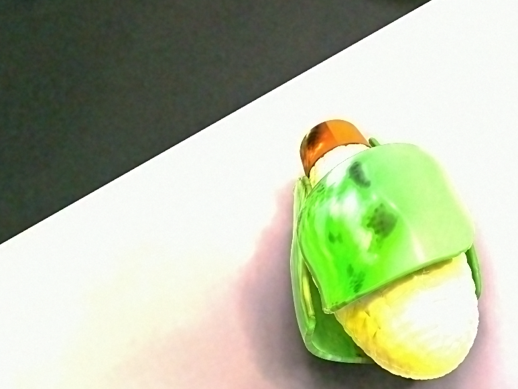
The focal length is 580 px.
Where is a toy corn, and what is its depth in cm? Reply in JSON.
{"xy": [372, 212], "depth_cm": 12.2}
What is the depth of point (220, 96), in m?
0.235
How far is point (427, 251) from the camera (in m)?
0.117
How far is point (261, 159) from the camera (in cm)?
19.9
